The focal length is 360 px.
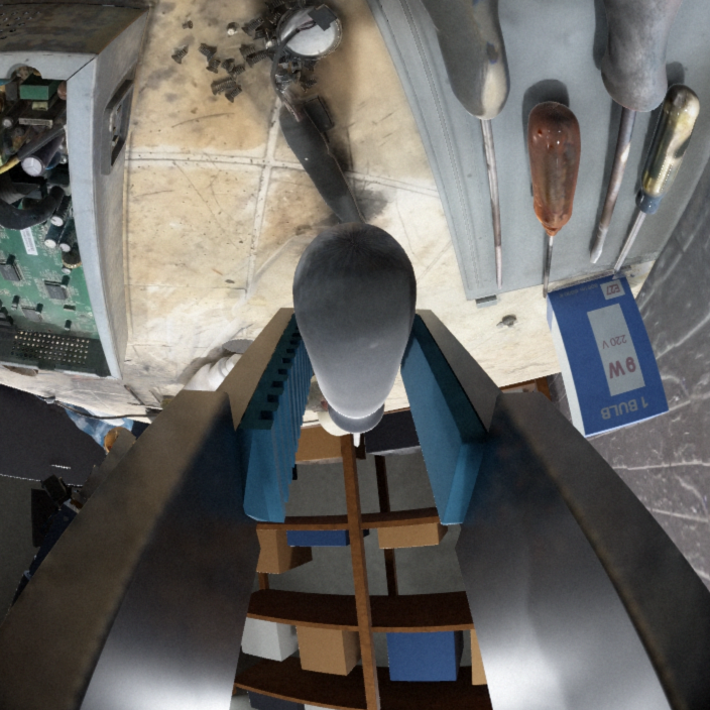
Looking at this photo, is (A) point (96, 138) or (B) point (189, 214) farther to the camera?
(B) point (189, 214)

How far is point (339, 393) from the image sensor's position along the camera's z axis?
0.283 ft

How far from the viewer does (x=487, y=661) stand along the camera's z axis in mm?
29

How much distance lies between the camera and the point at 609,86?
85 millimetres

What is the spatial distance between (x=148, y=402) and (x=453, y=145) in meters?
0.54

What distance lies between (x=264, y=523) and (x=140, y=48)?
1.55 metres

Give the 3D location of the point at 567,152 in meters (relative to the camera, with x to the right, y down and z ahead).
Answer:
(0.086, -0.081, 0.113)

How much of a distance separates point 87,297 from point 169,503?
26.3 cm

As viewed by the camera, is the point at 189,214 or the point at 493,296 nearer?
the point at 189,214

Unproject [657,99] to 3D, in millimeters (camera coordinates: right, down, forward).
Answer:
(111, -92, 75)

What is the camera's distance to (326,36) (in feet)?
0.29

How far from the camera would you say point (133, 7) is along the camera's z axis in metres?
0.06

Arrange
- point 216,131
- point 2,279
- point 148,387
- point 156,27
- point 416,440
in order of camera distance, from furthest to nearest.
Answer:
point 416,440, point 148,387, point 2,279, point 216,131, point 156,27

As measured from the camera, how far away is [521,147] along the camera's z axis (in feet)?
0.46

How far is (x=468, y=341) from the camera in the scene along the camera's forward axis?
1.235ft

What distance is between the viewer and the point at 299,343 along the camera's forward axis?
0.214 feet

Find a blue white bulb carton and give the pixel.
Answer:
(589, 328)

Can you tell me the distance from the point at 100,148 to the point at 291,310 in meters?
0.09

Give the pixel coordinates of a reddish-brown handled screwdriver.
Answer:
(546, 137)
